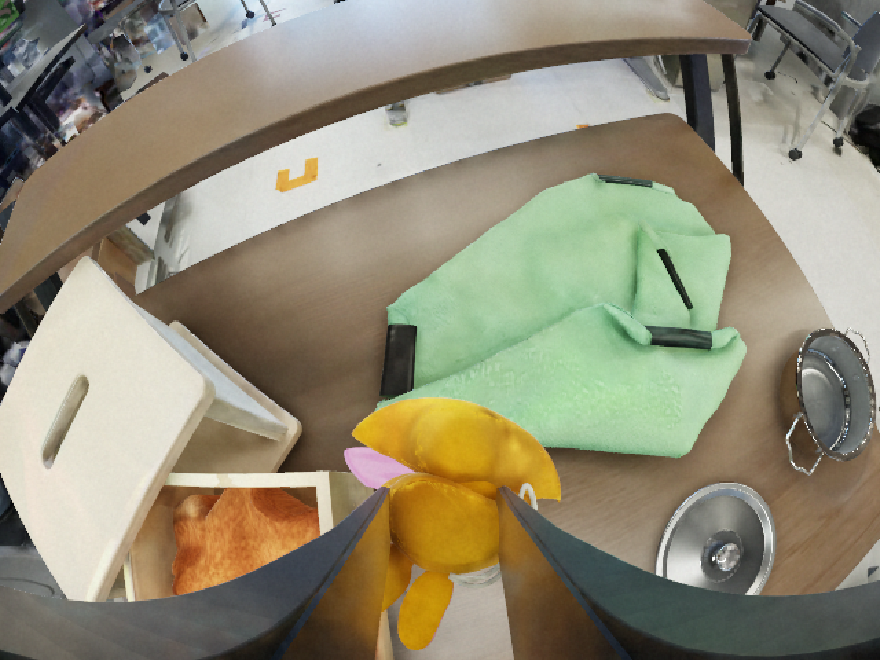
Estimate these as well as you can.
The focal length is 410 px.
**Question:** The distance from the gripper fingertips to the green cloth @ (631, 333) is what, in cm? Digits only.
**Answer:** 17.2

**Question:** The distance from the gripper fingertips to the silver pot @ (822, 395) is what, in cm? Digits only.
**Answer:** 31.9

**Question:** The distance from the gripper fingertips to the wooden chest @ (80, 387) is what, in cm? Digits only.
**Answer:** 19.6

